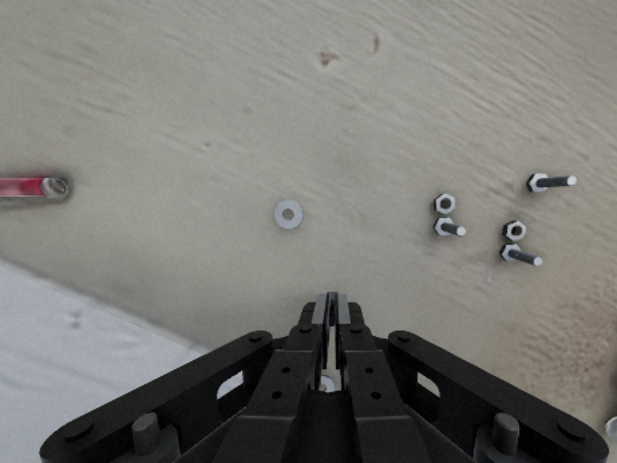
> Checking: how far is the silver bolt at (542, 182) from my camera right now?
141 millimetres
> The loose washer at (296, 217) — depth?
171 millimetres
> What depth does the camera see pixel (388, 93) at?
156 millimetres
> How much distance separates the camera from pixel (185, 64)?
170 millimetres
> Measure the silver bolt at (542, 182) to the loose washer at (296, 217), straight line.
157 millimetres
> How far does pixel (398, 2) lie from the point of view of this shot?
149 millimetres
